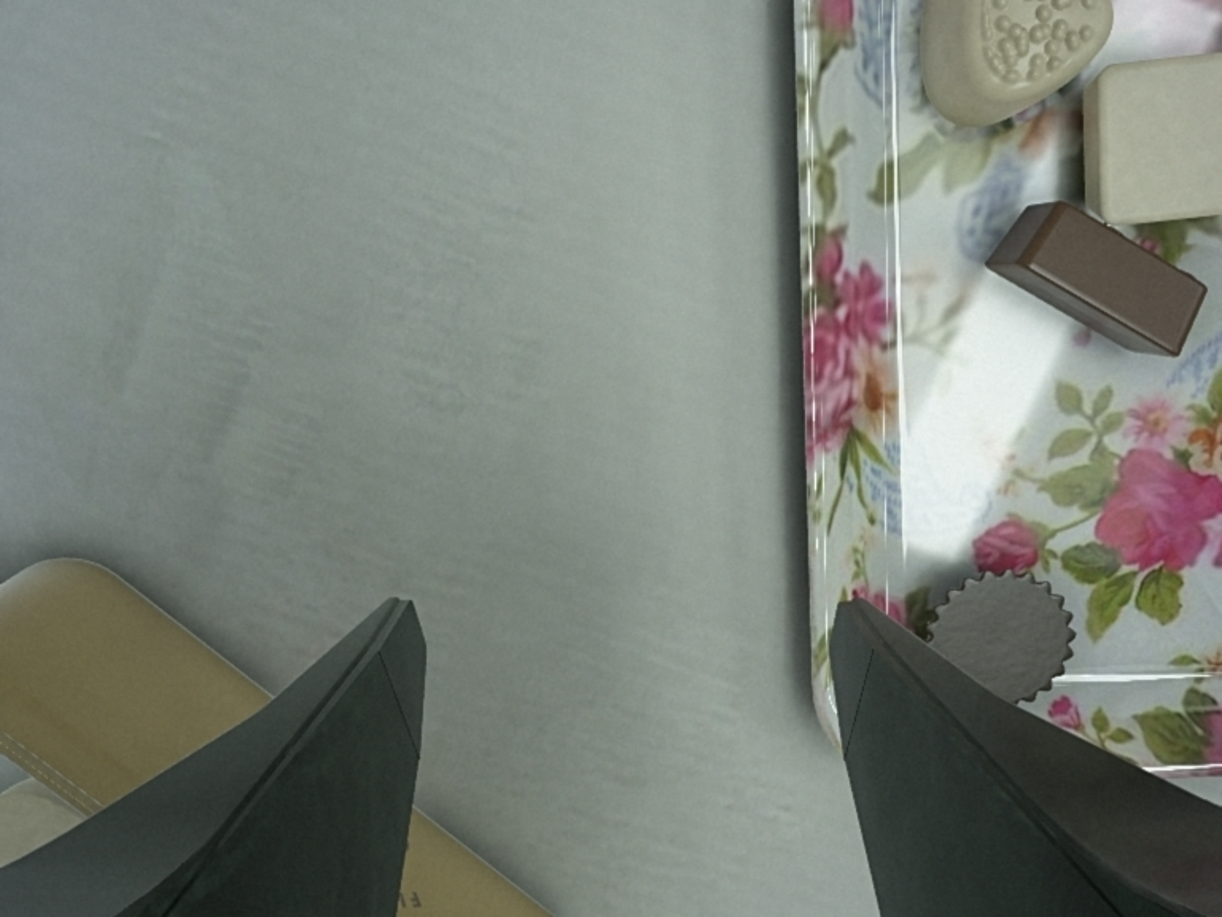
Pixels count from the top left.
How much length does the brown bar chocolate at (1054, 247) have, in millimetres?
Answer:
Looks like 36 mm.
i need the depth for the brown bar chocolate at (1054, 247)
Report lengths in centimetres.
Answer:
About 21.2 cm from the camera.
